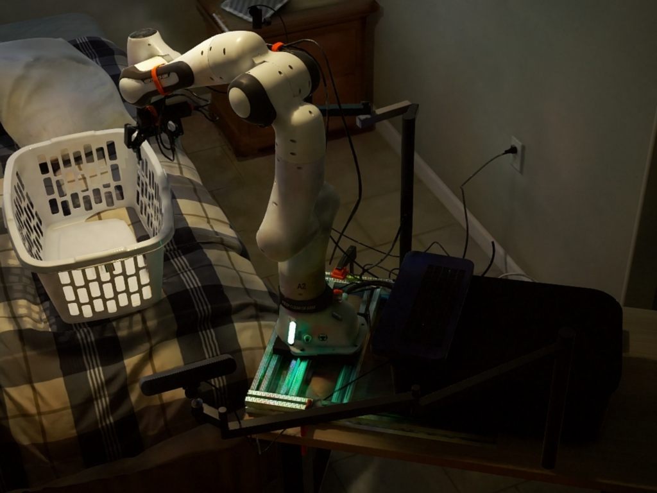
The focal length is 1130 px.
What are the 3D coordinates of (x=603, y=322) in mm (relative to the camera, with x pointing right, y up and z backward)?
(627, -173, -2579)

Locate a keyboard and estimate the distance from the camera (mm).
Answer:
[431,294], 2634 mm

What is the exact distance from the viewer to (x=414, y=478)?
134.38 inches

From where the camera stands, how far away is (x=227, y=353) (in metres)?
2.961

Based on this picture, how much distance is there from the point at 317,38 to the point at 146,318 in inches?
78.07

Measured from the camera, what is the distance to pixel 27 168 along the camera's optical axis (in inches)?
125.53

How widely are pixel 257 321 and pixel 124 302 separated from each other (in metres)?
0.358

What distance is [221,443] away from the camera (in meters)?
3.158

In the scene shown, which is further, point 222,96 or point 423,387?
point 222,96

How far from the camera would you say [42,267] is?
108.43 inches

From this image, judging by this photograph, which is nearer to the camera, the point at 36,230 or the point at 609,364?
the point at 609,364

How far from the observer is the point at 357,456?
3.486 metres

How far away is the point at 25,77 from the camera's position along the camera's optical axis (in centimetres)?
361.8

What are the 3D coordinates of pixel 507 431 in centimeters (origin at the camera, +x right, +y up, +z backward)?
(40.4, -41.8, -255.4)

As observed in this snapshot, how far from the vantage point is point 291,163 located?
2426 mm

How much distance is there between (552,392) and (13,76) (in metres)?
2.123

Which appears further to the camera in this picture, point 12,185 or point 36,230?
point 36,230

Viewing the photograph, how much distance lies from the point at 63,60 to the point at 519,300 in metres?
1.836

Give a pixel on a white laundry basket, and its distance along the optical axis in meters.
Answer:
[83,291], 3.060 meters
